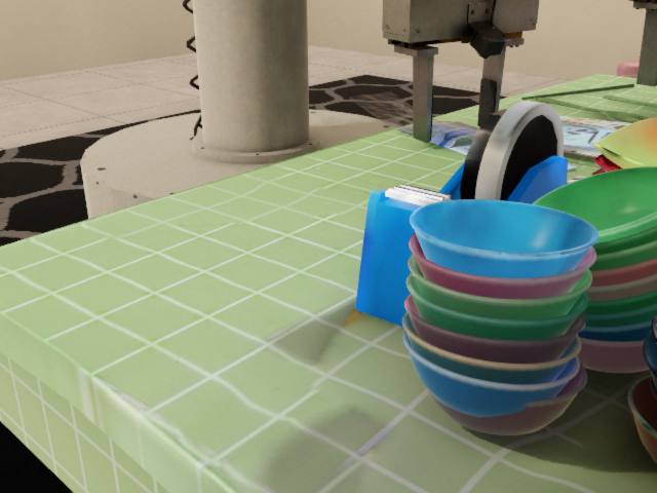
1. What is the distance between the bowl at x=629, y=289 and the green chopstick at x=555, y=93, measured point to point, in centimetres?
70.2 centimetres
2. What's the distance from my viewpoint to the surface at x=396, y=215, in centimetres?
38.6 centimetres
3. what is distance between the surface at x=191, y=40 and the surface at x=275, y=65
I need it in centimetres.
19.1 centimetres
4. Tell me the distance from the camera to the green chopstick at x=555, y=93. I need it in centimetres.
97.2 centimetres
5. Determine the distance from the surface at x=527, y=221 to the surface at x=535, y=141. I need it in centimetres.
13.6 centimetres
6. am i right that the surface at x=275, y=65 is further from camera than the bowl at x=629, y=289
yes
